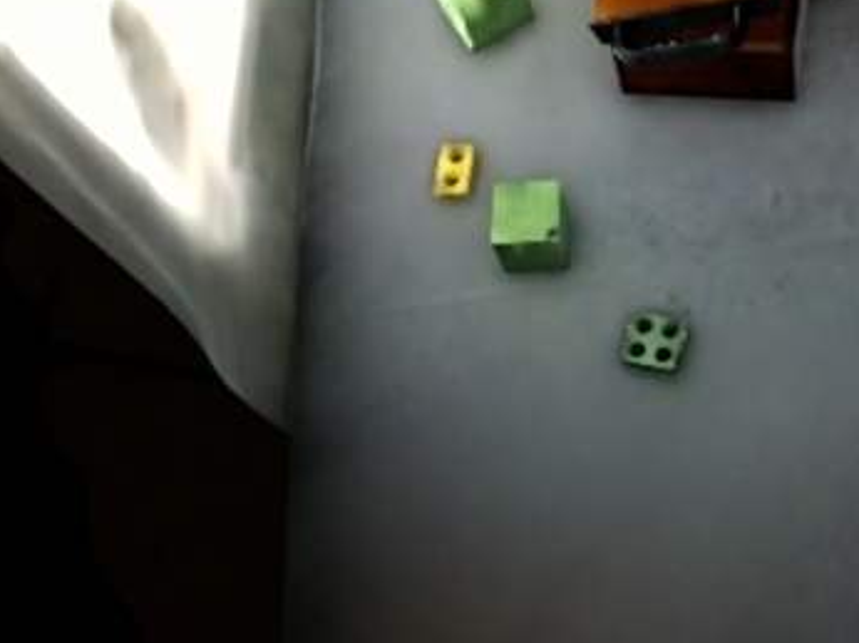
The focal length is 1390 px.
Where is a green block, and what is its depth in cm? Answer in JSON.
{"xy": [527, 222], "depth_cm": 102.5}
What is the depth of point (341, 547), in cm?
100.7
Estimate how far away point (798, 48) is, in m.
1.060
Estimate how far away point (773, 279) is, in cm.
102.7
